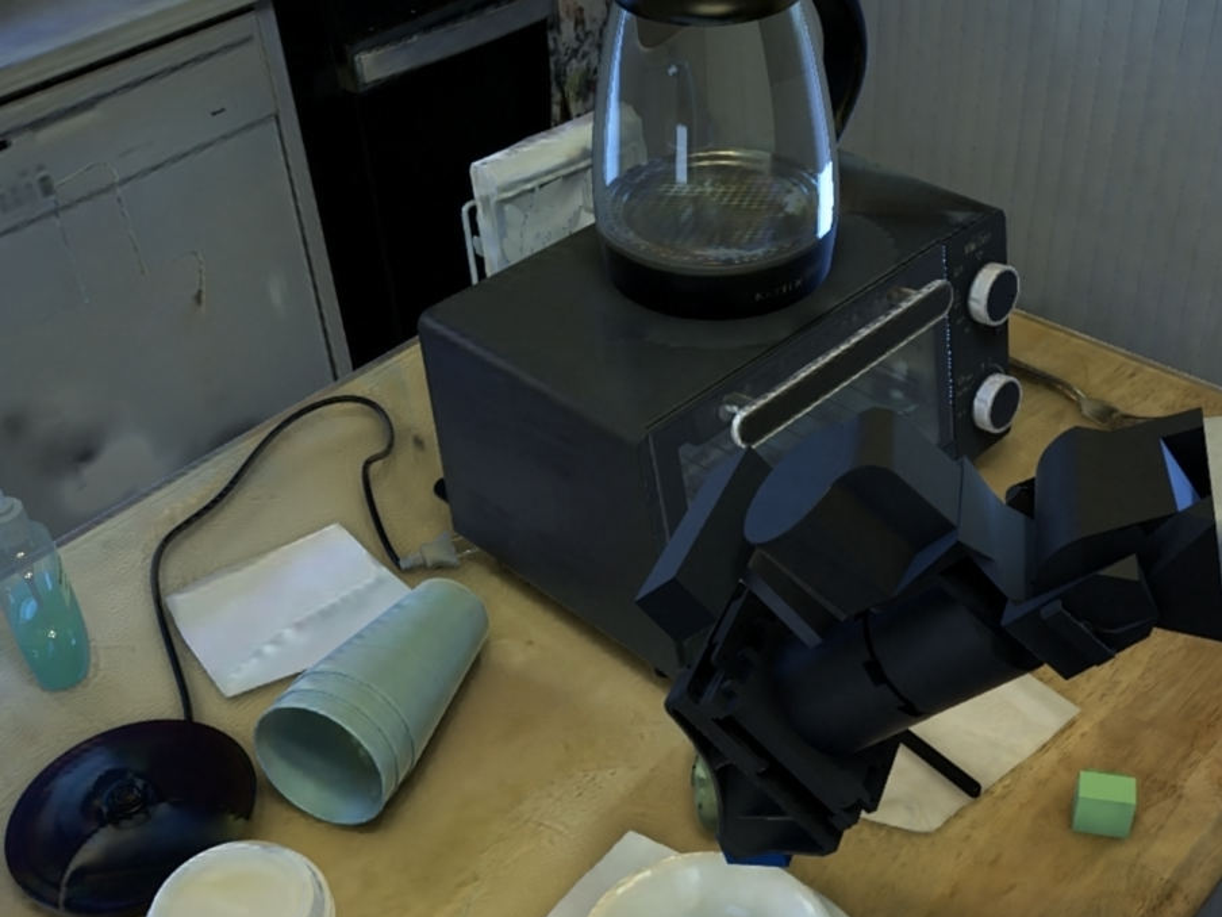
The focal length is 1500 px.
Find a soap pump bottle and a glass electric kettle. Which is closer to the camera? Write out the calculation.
Soap pump bottle: at (34, 563), depth ≈ 94.7 cm
Glass electric kettle: at (677, 114), depth ≈ 85.9 cm
Depths: 85.9 < 94.7
Answer: glass electric kettle
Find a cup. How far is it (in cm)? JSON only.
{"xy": [422, 678], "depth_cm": 90.8}
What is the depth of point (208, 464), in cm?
118.5
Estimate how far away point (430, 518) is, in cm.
112.4
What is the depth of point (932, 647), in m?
0.573
